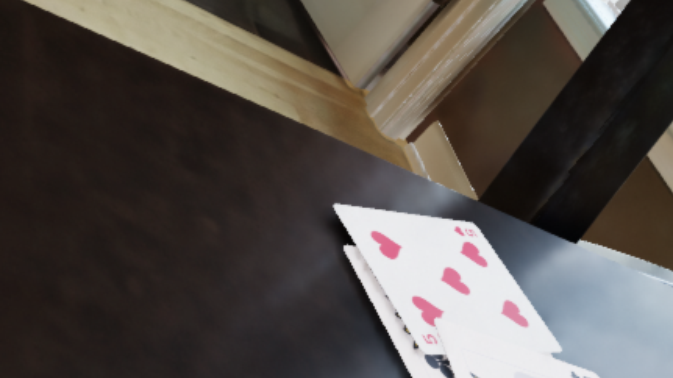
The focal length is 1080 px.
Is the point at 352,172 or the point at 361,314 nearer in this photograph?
the point at 361,314

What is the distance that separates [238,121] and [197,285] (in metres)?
0.095

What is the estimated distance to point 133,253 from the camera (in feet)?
0.929

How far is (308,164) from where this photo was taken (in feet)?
1.260

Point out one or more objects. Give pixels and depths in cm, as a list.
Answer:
- playing card (437, 375): 33.6 cm

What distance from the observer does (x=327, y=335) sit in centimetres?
31.5

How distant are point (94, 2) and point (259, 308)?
1801 millimetres

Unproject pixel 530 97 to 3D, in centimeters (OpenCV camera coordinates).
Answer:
(40.0, -18.9, 227.1)

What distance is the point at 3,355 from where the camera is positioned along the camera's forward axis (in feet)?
0.751

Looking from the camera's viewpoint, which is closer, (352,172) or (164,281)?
(164,281)

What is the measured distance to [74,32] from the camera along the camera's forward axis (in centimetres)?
34.4

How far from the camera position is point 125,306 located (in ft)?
0.873

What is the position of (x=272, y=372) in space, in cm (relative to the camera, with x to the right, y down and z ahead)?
(-1.7, 4.9, 28.6)

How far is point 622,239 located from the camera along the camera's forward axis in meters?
1.978

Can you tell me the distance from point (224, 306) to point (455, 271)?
123 mm

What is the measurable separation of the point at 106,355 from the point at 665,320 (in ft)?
1.076

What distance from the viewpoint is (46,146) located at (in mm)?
291

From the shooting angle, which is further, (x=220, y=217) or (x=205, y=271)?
(x=220, y=217)
